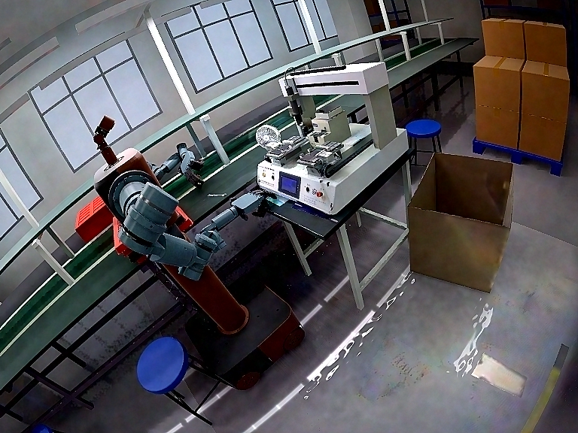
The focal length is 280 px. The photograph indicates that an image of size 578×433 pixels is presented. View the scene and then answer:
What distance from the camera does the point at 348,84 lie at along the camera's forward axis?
39.44 inches

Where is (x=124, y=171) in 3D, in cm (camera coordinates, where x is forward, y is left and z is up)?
(73.5, 49.8, 13.6)

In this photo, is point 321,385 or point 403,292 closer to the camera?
point 321,385

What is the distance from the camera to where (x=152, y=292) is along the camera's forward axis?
2194 millimetres

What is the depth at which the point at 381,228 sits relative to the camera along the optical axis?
1.924 meters

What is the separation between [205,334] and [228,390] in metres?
0.358

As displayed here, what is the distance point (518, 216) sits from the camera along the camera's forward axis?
151.0cm

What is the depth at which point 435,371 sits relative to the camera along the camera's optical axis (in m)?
1.061

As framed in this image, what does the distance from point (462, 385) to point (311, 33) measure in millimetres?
2547

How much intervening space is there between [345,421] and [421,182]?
1278mm

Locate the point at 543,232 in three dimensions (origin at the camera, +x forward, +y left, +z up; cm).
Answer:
(132.2, -172.4, -10.9)

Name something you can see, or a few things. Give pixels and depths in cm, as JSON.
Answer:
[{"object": "large open carton", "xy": [470, 254], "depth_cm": 118.1}, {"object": "stool", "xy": [428, 130], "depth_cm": 187.9}, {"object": "white desk fan", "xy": [266, 137], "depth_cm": 142.8}, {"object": "white machine", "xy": [339, 150], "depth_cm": 109.3}]

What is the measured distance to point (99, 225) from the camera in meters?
1.588

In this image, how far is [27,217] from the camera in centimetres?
108.5

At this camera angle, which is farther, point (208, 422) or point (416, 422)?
point (208, 422)

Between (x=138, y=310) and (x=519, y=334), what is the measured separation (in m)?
2.721

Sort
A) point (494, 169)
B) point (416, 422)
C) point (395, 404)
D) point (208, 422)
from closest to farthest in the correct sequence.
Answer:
point (416, 422) < point (395, 404) < point (208, 422) < point (494, 169)

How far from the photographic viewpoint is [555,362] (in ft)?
2.522
